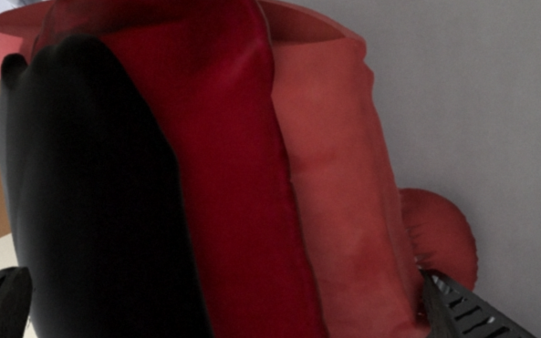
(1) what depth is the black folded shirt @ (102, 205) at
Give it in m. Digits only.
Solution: 0.111
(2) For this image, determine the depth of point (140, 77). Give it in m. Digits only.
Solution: 0.109
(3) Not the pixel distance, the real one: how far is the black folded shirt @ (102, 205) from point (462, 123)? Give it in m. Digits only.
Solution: 0.074
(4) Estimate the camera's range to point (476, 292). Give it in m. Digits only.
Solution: 0.138
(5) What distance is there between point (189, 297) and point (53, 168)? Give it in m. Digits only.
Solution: 0.042
